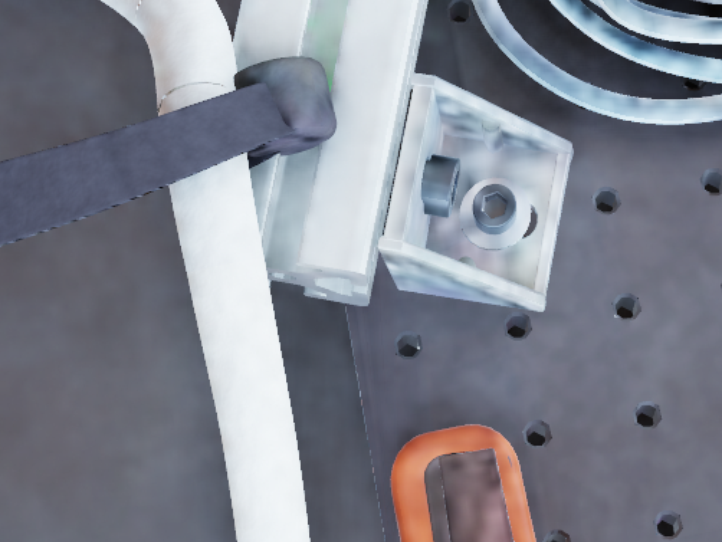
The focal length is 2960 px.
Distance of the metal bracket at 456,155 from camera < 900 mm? Yep
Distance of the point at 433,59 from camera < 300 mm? Nope
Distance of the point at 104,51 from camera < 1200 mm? Yep
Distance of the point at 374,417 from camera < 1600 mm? Yep
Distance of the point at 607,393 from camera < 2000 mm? Yep
